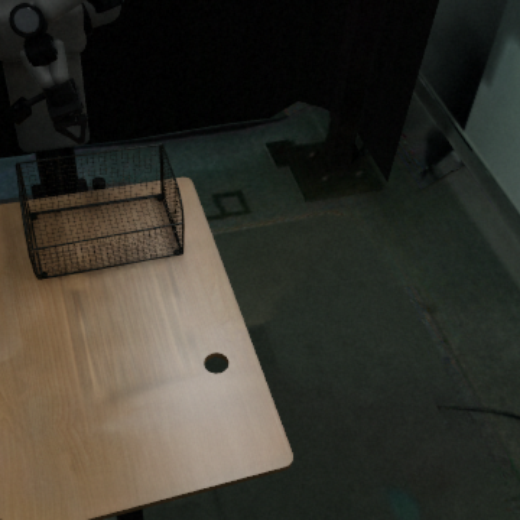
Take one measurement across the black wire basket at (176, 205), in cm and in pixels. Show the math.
Real size ≈ 36.9 cm
Edge pixels: (23, 222), (180, 195)
Apparent size = sqrt((180 - 23)^2 + (222 - 195)^2) = 159 px
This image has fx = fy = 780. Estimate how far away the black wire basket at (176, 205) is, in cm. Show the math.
Depth = focal length * real size / apparent size = 780 * 36.9 / 159 = 181.0 cm
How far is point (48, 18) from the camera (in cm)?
148.4
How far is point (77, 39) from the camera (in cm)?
170.8
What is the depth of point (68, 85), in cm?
156.0
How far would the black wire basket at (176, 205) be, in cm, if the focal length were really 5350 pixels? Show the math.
Depth = focal length * real size / apparent size = 5350 * 36.9 / 159 = 1241.6 cm
